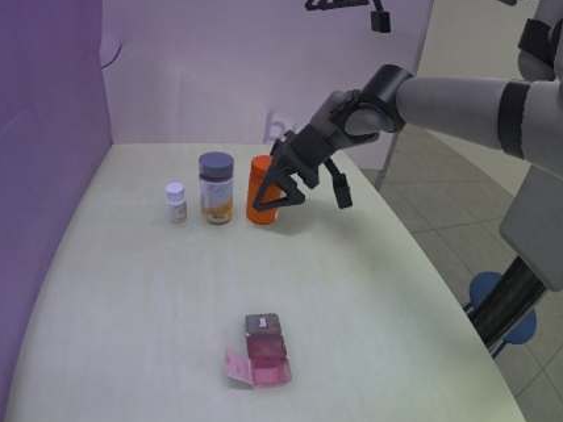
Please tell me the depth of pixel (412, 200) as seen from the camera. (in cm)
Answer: Measured from the camera, pixel (412, 200) is 215 centimeters away.
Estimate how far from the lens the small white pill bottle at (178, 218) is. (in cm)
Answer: The depth at the small white pill bottle at (178, 218) is 44 centimeters.
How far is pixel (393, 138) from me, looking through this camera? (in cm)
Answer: The distance from the camera to pixel (393, 138) is 82 centimeters.
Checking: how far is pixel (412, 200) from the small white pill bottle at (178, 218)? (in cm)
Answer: A string stretched from pixel (412, 200) to the small white pill bottle at (178, 218) would measure 208 centimeters.
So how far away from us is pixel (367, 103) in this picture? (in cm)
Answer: The range from the camera to pixel (367, 103) is 29 centimeters.
